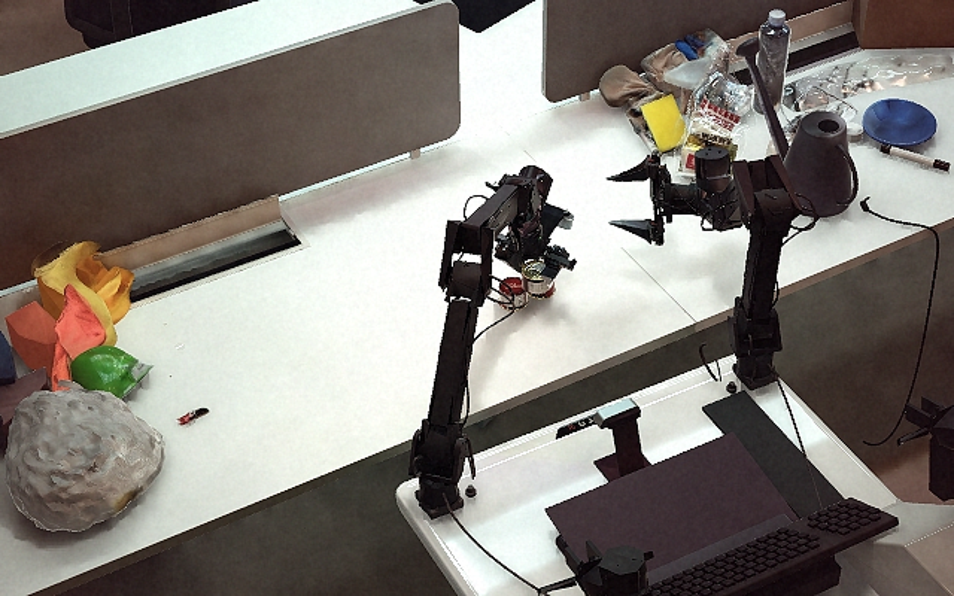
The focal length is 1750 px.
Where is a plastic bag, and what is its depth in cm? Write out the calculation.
Pixel: (57, 468)
Edge pixels: (25, 513), (122, 401)
Size in the image = sqrt((122 - 25)^2 + (513 - 401)^2) = 148 px
Real size ≈ 24.2 cm
Distance from the camera = focal length * real size / size in the image = 1750 * 24.2 / 148 = 286.1 cm
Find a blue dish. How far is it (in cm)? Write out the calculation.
Pixel: (883, 115)
Edge pixels: (861, 122), (935, 122)
Size in the image = 935 - 861 = 74 px
Real size ≈ 14.9 cm
Distance from the camera = focal length * real size / size in the image = 1750 * 14.9 / 74 = 352.4 cm
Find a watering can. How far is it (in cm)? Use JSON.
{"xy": [829, 157], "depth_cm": 328.0}
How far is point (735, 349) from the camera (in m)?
2.947
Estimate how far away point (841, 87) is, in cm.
365.8
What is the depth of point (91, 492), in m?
2.719
